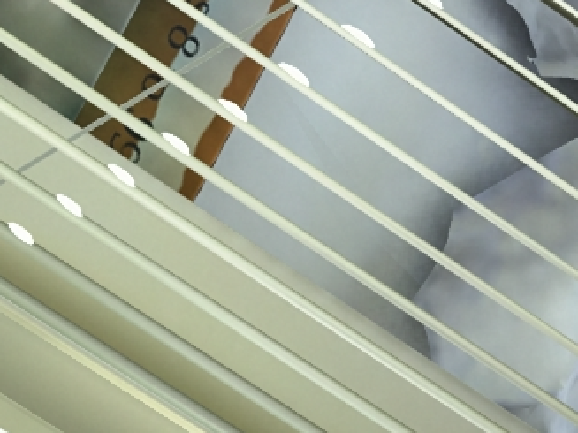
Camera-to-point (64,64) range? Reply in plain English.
The estimated depth of point (64,64) from the camera is 75.3 centimetres.
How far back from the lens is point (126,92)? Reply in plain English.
Point (126,92) sits 76.3 centimetres from the camera.
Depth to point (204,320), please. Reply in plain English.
The z-distance from the camera to point (204,320) is 73.2 centimetres.
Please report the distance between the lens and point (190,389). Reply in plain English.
The camera sees point (190,389) at a depth of 72.6 centimetres.
